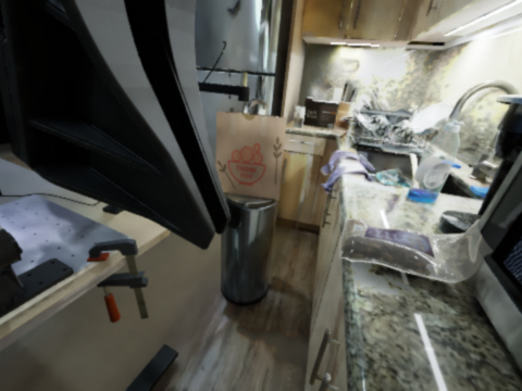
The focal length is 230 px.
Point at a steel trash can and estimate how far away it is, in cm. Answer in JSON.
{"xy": [255, 249], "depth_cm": 114.8}
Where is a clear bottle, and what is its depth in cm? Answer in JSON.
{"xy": [426, 177], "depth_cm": 67.2}
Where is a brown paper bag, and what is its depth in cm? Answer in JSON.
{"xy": [241, 141], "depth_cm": 98.7}
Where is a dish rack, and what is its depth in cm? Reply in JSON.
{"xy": [381, 143], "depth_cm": 138.7}
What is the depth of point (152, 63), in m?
0.10
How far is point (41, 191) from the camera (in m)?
0.79
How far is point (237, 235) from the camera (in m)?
1.11
